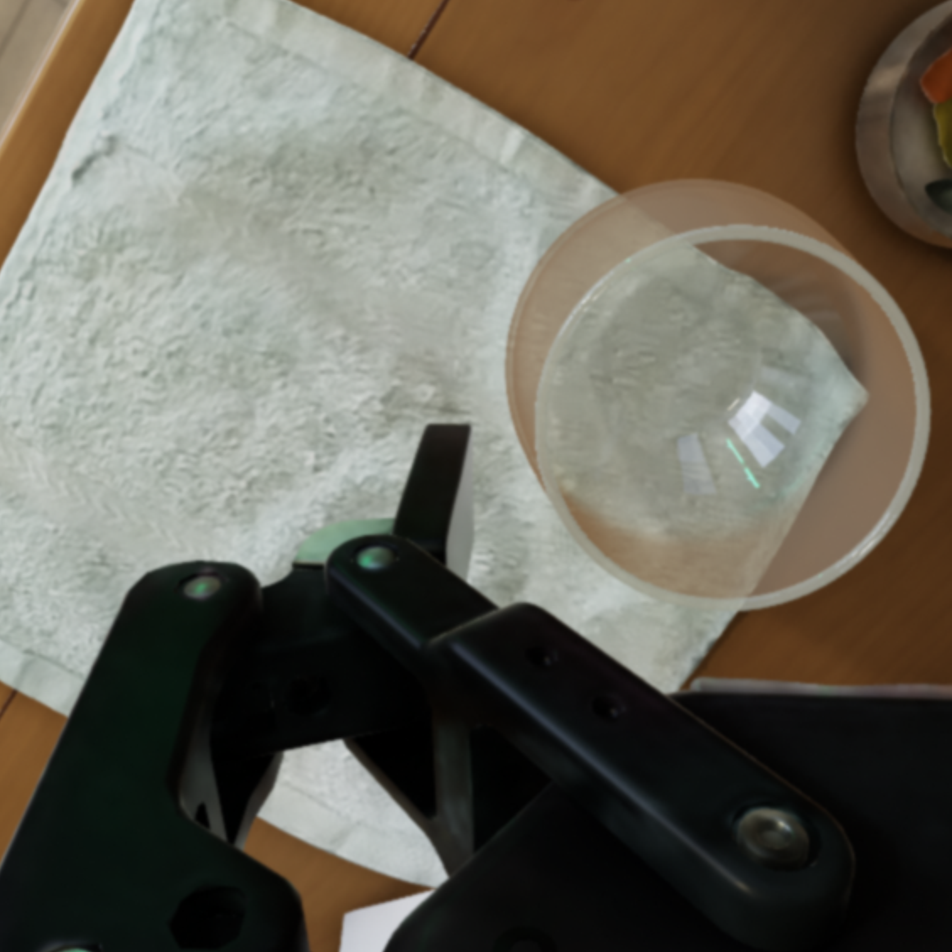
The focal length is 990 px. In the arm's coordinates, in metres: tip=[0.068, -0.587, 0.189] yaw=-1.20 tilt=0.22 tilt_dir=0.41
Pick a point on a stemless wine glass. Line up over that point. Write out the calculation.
Stemless wine glass: pixel (664, 335)
Spot straight below the gripper: (671, 364)
Error right in the image: about -0.002 m
Error up in the image: about 0.007 m
Image right, in the arm's axes = (cos(yaw), sin(yaw)) = (cos(-1.20), sin(-1.20)) = (0.362, -0.932)
Image up, in the arm's axes = (-sin(yaw), cos(yaw)) = (0.932, 0.362)
Move = error right * image right + error up * image up = -0.002 * (0.362, -0.932) + 0.007 * (0.932, 0.362) = (0.006, 0.004) m
Target = tip + move = (0.068, -0.587) + (0.006, 0.004) = (0.074, -0.583) m
Distance to move = sqrt(0.006^2 + 0.004^2) = 0.007 m
Already lined up (within 0.02 m)? 0.007 < 0.02, so yes
